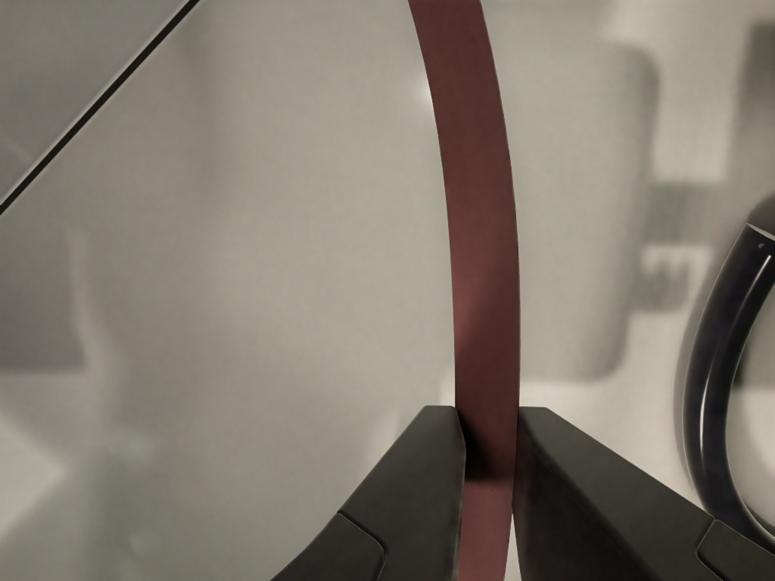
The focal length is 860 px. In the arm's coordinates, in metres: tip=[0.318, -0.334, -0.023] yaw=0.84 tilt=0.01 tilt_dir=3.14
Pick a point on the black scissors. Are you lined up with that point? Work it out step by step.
Black scissors: at (711, 404)
Spot straight below the gripper: (447, 294)
Offset right in the picture ≈ 0.049 m
Offset up in the picture ≈ -0.017 m
Picture right, in the arm's axes = (cos(yaw), sin(yaw)) = (cos(0.84), sin(0.84)) = (0.667, 0.745)
Picture up, in the arm's axes = (-sin(yaw), cos(yaw)) = (-0.745, 0.667)
Move = offset right × picture right + offset up × picture up = 0.049 × (0.667, 0.745) + (-0.017) × (-0.745, 0.667) = (0.045, 0.025) m
New position = tip + move = (0.318, -0.334) + (0.045, 0.025) = (0.363, -0.309) m
Length of the move = √(0.045² + 0.025²) = 0.051 m
Lined up (within 0.02 m)? 0.051 ≥ 0.02, so no
